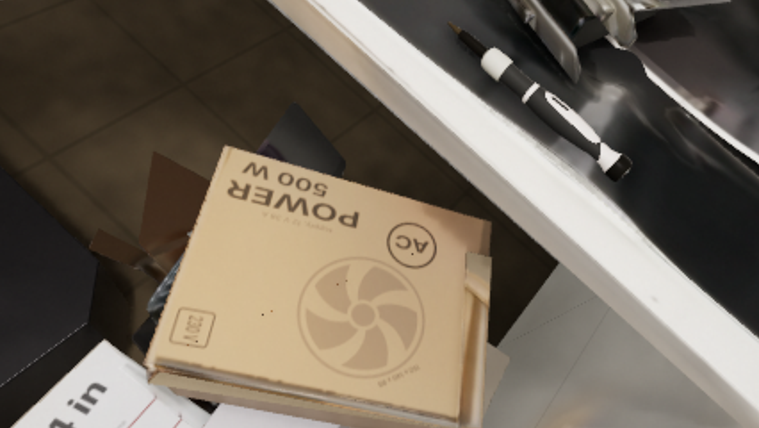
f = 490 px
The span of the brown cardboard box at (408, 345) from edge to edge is 9.1 in.
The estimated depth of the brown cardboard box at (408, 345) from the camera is 14.5 in.
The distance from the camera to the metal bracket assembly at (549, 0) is 12.9 in.
